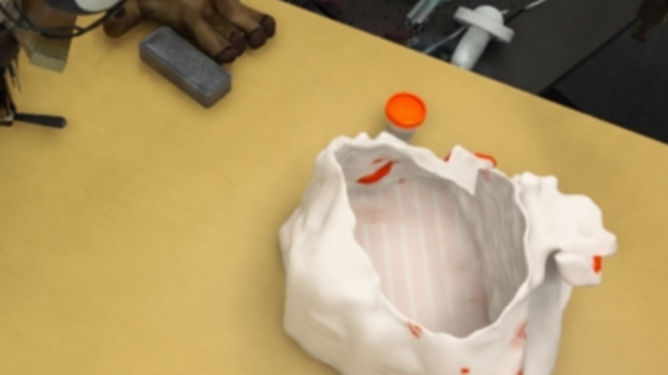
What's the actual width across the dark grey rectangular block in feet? 0.2
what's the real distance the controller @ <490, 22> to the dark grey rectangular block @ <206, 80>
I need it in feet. 1.4
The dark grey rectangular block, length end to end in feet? 0.4
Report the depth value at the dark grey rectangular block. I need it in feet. 3.9
